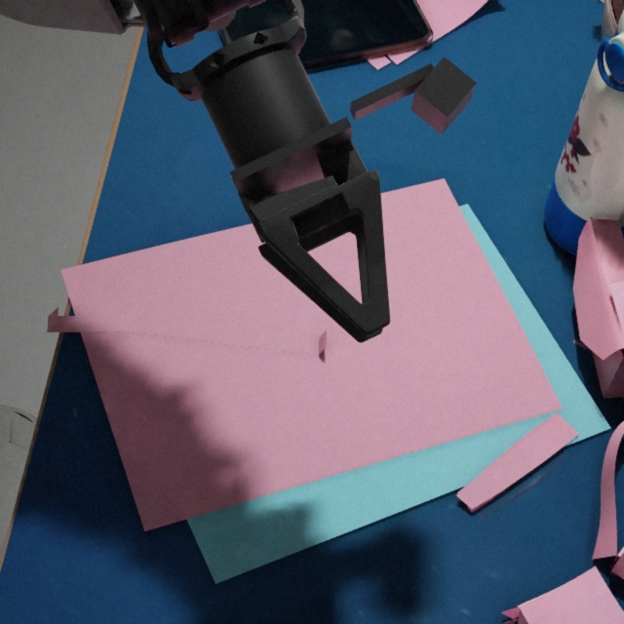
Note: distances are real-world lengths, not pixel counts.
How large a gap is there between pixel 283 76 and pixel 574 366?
37.5cm

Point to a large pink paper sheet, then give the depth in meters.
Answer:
(339,418), 0.968 meters

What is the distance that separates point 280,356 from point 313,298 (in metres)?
0.22

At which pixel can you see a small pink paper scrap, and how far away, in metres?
(559, 436), 0.975 metres

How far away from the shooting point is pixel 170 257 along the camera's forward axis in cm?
103.0

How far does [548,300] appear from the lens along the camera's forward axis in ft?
3.43

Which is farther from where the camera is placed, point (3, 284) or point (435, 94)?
point (3, 284)

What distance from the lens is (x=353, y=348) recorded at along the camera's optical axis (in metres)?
1.00

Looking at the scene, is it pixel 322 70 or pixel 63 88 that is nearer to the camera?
pixel 322 70

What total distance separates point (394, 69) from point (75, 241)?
0.88m

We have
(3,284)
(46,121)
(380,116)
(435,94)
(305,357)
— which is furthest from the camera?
(46,121)

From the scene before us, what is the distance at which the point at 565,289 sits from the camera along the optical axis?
105.2 centimetres

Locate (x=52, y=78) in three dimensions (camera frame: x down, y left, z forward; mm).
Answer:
(-345, 384, 2104)

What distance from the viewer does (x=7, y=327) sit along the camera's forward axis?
185.6cm

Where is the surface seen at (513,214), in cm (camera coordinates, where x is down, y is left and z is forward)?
(-7.5, -15.4, 108.7)

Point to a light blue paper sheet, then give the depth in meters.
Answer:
[421, 481], 0.949 meters

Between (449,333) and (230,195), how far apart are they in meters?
0.20

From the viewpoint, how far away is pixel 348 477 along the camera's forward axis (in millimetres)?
945

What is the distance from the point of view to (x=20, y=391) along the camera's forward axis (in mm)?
1805

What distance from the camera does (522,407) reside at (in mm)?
987
